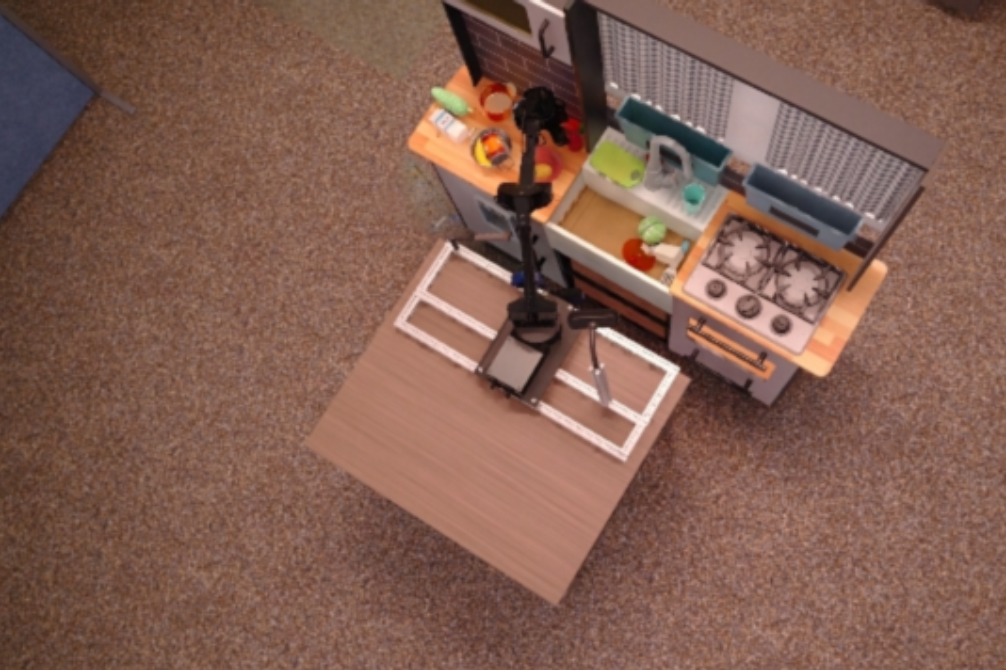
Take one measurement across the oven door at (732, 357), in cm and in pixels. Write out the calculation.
Physical size ≈ 31.4 cm
Edges: (670, 323), (783, 386)
Apparent size = √((783 - 670)² + (386 - 323)²) = 129 px
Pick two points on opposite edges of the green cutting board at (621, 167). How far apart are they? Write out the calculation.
Physical size ≈ 12.9 cm
Edges: (595, 151), (642, 180)
Apparent size = √((642 - 595)² + (180 - 151)²) = 55 px
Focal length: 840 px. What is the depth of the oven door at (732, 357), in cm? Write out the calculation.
Distance = focal length × physical size / apparent size = 840 × 31.4 / 129 = 204.5 cm
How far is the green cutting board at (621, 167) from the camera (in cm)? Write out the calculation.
Distance = focal length × physical size / apparent size = 840 × 12.9 / 55 = 197.0 cm
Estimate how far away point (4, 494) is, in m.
2.457
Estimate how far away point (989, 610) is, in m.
2.140
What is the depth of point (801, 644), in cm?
216.5
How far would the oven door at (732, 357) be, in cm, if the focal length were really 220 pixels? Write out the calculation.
Distance = focal length × physical size / apparent size = 220 × 31.4 / 129 = 53.6 cm
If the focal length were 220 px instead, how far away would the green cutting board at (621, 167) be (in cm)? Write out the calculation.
Distance = focal length × physical size / apparent size = 220 × 12.9 / 55 = 51.6 cm
